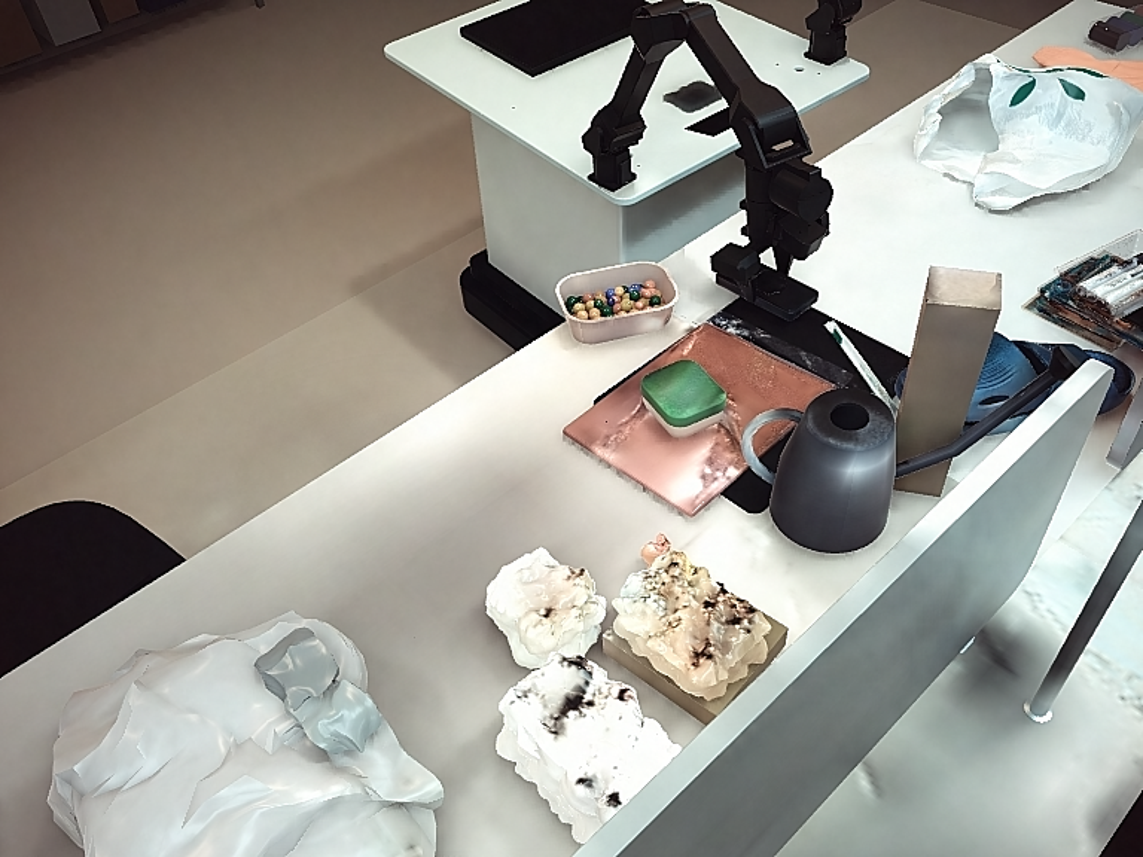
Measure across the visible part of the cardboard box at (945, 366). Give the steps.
True span ≈ 7.3 cm
Edge pixels: (909, 358), (980, 374)
Apparent span = sqrt((980 - 909)^2 + (374 - 358)^2) = 73 px
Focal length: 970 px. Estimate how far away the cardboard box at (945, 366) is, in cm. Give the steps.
Depth = focal length * true span / apparent span = 970 * 7.3 / 73 = 97.0 cm
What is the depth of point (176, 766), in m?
0.840
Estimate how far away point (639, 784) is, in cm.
84.0
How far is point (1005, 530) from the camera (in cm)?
85.2
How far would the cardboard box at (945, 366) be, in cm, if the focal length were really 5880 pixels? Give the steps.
Depth = focal length * true span / apparent span = 5880 * 7.3 / 73 = 588.0 cm
